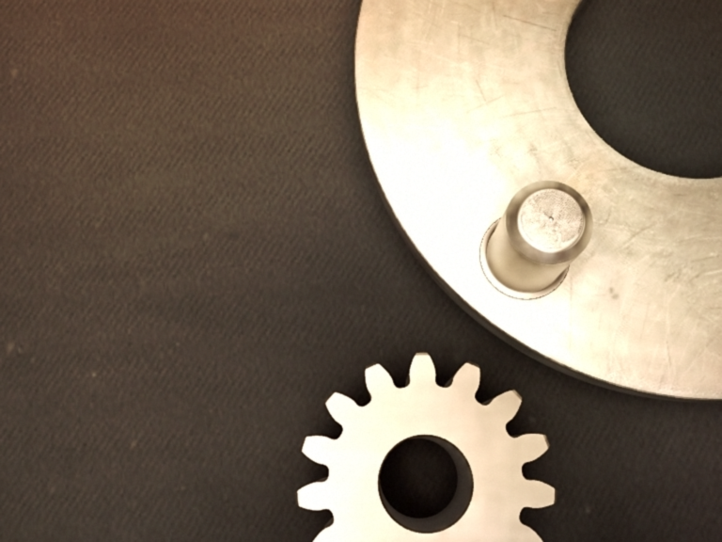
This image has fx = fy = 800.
Q: camera to the surface at [719, 516] longer than camera to the silver planetary gear at [357, 497]? Answer yes or no.
A: yes
Q: Tell me the distance from the camera to the surface at [23, 243]. In cm, please. Roughly is fine. Spell it out.
A: seventeen centimetres
Q: Distance of the silver planetary gear at [357, 497] relative to the surface at [655, 322]? In cm, please. Roughly is fine. Spell it out.
A: seven centimetres
Q: I'd like to know how much farther the surface at [54, 213] is than the surface at [465, 406] from where the camera is. In cm, please. Roughly is fine. Spell it out.
A: four centimetres
Q: what is distance of the surface at [379, 238] to the camera
In cm, please. Roughly is fine. Spell it out.
A: seventeen centimetres
Q: the depth at the surface at [483, 332]? In cm, please. Roughly is fine. Spell it out.
A: sixteen centimetres
